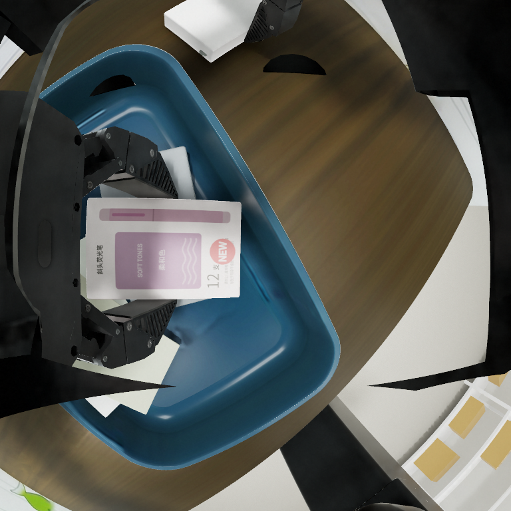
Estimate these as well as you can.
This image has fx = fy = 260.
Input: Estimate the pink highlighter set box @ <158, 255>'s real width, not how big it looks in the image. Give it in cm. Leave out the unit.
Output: 7.5
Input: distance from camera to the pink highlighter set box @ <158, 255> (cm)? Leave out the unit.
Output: 18.2
